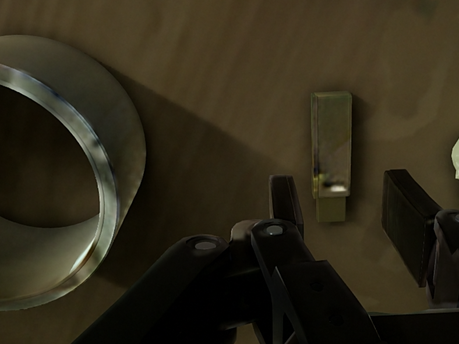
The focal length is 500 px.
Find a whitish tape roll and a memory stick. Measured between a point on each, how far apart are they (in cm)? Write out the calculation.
Whitish tape roll: pixel (12, 270), depth ~ 18.9 cm
Memory stick: pixel (331, 158), depth ~ 20.4 cm
Gap in the image plane ~ 12.9 cm
Depth gap = 20.4 - 18.9 = 1.5 cm
Distance = sqrt(gap in the image plane**2 + depth gap**2) = sqrt(12.9**2 + 1.5**2) = 13.0 cm
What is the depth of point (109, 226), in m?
0.165
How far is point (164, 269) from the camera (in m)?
0.109
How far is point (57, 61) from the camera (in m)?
0.170
